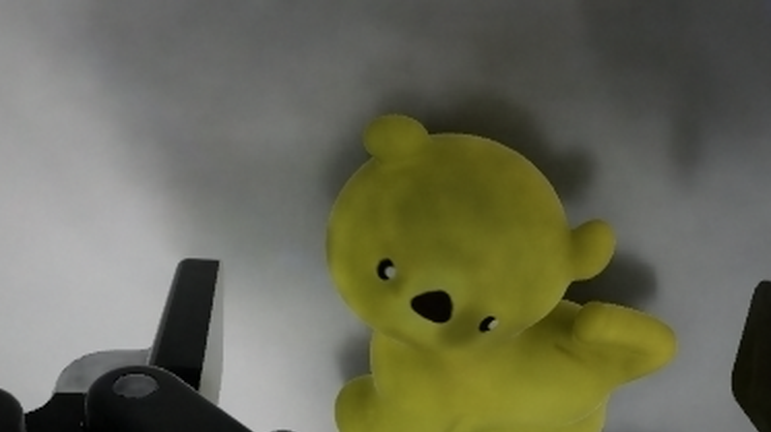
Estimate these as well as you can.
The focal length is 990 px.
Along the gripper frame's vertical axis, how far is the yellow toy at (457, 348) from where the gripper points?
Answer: Down: 19 millimetres
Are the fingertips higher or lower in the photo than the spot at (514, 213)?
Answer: Lower
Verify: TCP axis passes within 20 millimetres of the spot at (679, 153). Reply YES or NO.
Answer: NO
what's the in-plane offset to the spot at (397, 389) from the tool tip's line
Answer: Left: 9 millimetres, down: 33 millimetres
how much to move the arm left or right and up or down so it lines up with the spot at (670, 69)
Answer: Right: 42 millimetres, up: 29 millimetres
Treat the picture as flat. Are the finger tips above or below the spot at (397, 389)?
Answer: Above
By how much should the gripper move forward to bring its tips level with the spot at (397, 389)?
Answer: Approx. 19 millimetres
